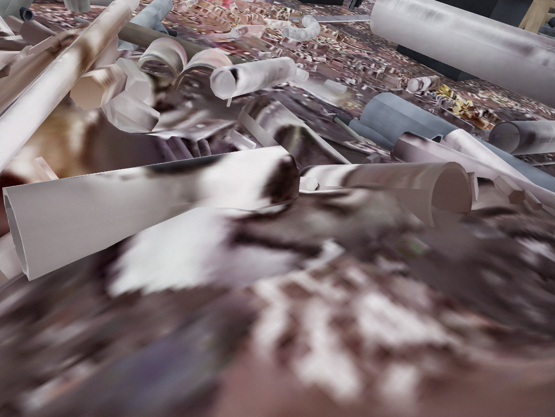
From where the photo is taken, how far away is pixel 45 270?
92 millimetres

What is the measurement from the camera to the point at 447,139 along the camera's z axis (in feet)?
0.79

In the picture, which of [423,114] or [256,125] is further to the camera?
[423,114]

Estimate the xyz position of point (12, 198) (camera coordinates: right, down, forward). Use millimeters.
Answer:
(-57, -2, 88)

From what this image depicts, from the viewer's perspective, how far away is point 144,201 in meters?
0.10

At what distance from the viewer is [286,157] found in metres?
0.13

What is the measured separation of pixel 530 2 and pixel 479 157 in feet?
2.26

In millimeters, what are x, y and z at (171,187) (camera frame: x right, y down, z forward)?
(-28, -6, 107)

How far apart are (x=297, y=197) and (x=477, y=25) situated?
0.41 m

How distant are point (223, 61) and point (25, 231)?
0.27m

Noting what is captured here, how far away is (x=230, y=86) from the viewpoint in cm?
28.1

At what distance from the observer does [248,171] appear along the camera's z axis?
12.2 cm

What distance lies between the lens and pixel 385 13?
1.615 ft

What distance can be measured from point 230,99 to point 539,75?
312 mm

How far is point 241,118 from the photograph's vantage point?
286 millimetres

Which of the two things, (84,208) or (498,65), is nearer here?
(84,208)

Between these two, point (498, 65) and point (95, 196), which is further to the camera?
point (498, 65)
